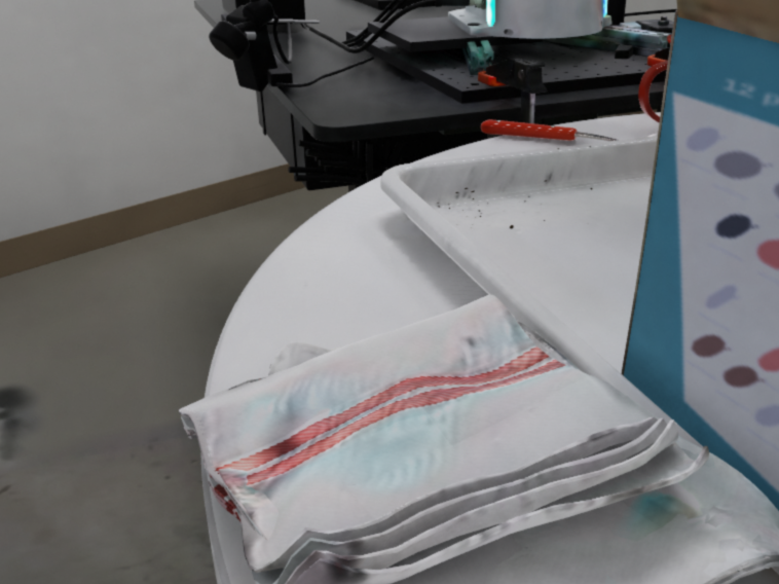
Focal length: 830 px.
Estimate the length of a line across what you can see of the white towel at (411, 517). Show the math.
Physical size ≈ 13.3 cm
Endpoints: (251, 574), (676, 423)
Apparent size = √((676 − 251)² + (574 − 423)²) = 451 px
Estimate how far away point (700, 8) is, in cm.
27.3
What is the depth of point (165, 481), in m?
1.50
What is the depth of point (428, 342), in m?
0.34
